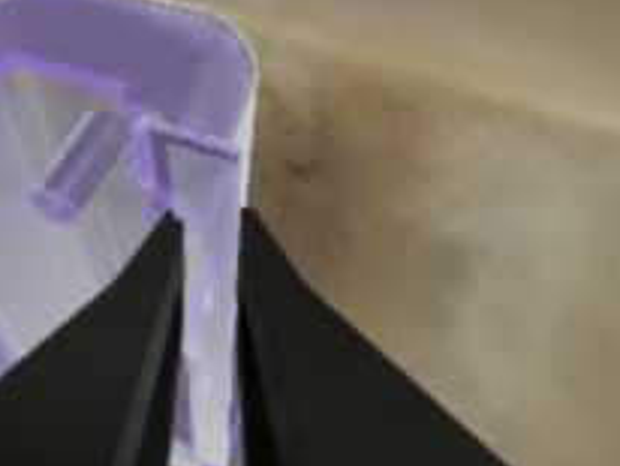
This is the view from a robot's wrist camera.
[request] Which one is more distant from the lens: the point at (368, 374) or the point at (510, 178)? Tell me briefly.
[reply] The point at (510, 178), I'd say.
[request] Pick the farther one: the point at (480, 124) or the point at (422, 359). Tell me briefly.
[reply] The point at (422, 359) sits farther back.
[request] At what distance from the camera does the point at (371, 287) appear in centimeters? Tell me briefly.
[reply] 30.0cm, roughly.
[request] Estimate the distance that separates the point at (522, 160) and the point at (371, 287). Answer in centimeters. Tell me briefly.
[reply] About 9.5cm, straight-line.
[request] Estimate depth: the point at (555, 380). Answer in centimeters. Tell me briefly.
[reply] Around 26.5cm.
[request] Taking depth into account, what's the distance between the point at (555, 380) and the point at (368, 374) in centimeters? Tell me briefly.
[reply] 22.1cm or so.
